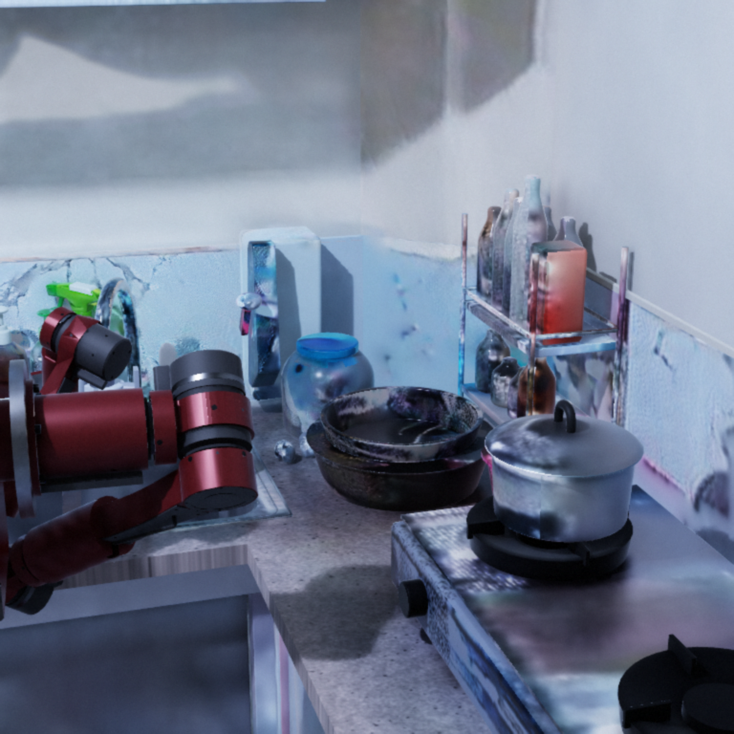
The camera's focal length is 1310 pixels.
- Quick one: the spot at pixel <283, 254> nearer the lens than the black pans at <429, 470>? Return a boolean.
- False
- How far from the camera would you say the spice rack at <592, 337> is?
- 7 feet.
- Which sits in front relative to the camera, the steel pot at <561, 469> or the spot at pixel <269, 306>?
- The steel pot at <561, 469>.
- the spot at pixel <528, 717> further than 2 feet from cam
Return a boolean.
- True
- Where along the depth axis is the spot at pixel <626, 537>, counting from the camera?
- 5 feet.
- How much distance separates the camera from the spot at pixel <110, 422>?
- 5 feet.
